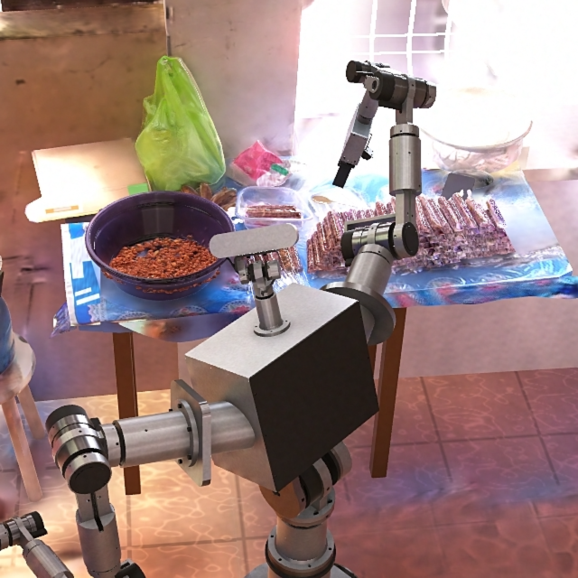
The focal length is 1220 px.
Q: depth of the green plastic bag at pixel (x=182, y=146)
1: 1.8 m
2: 3.0 m
A: 2
Q: Could you estimate how far the blue white plastic sheet at pixel (x=79, y=297) is from the camera?
1: 5.0 m
2: 2.8 m
A: 2
Q: How much distance separates the camera from the stool at pixel (x=20, y=368)?
1: 3.3 m
2: 6.1 m
A: 1
Q: How far are the purple plastic bowl at pixel (x=184, y=209) and the round lidded container at pixel (x=461, y=117) from each other?
1: 0.5 m
2: 0.8 m
A: 2
Q: how far away is the purple plastic bowl at pixel (x=184, y=209) from the camera in this shot
1: 6.3 m
2: 13.3 m
3: 2.9 m
4: 1.4 m
A: 3
Q: The surface at (x=178, y=391) and the round lidded container at pixel (x=461, y=117): which is further from the camera?
1: the surface at (x=178, y=391)
2: the round lidded container at pixel (x=461, y=117)
A: 2
